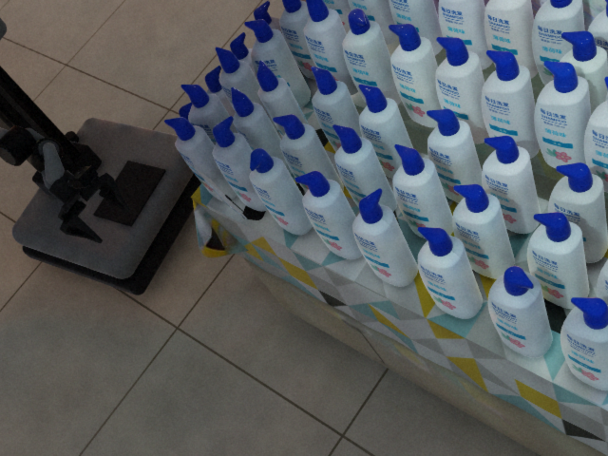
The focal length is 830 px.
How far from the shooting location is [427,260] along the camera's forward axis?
4.336 ft

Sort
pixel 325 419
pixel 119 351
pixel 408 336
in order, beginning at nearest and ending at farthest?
pixel 408 336
pixel 325 419
pixel 119 351

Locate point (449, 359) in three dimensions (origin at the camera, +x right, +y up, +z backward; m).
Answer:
(0.284, -0.256, -1.611)

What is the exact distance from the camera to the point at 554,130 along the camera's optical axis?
135.8 cm

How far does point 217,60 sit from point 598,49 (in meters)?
1.781

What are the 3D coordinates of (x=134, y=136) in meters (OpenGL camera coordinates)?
(-0.517, 0.279, -2.524)

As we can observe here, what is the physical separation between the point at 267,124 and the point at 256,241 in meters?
0.282

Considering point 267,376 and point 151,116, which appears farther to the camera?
point 151,116

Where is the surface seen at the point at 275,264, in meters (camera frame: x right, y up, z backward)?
(-0.063, -0.082, -1.857)

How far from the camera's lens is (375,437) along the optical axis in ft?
6.463

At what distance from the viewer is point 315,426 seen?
2037 mm

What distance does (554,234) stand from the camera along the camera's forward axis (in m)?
1.232

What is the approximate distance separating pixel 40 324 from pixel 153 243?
0.463 meters

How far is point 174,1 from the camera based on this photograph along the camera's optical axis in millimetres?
3149

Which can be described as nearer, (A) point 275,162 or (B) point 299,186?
(A) point 275,162

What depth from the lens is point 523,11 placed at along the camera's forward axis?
144.3 cm

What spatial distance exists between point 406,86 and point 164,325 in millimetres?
1150

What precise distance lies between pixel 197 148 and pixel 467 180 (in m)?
0.534

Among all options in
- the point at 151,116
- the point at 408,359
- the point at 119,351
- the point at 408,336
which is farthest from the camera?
the point at 151,116

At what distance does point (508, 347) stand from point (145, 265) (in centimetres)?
124.9

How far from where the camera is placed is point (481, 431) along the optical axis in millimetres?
1892

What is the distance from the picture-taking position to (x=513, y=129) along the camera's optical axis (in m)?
1.419

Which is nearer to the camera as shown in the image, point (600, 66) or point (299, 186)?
point (600, 66)
